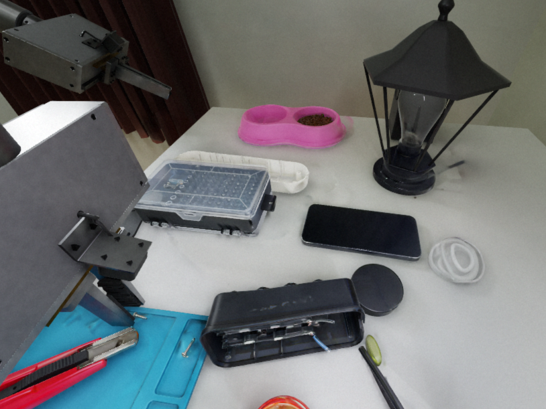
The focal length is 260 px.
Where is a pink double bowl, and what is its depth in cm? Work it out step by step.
Pixel: (269, 120)
Opposite edges: (240, 124), (345, 129)
Size in pixels = √((345 − 240)² + (129 − 124)²) = 105 px
True size ≈ 21.4 cm
Distance = focal length × true size / size in pixels = 260 × 21.4 / 105 = 53.0 cm
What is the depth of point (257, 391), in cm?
21.5
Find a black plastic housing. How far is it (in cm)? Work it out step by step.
Pixel: (259, 310)
Opposite edges: (200, 333), (362, 309)
Size in pixels = √((362 − 200)² + (333 − 309)²) = 164 px
True size ≈ 12.6 cm
Distance = focal length × true size / size in pixels = 260 × 12.6 / 164 = 20.0 cm
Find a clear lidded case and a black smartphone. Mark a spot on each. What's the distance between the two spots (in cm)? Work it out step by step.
Clear lidded case: at (189, 200), depth ≈ 30.7 cm
Black smartphone: at (363, 233), depth ≈ 33.1 cm
Difference in the image plane ≈ 21.6 cm
Depth difference = 33.1 − 30.7 = 2.4 cm
Straight-line distance = √(difference in the image plane² + depth difference²) = √(21.6² + 2.4²) = 21.7 cm
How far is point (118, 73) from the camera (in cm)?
43.2
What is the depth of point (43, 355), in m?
0.231
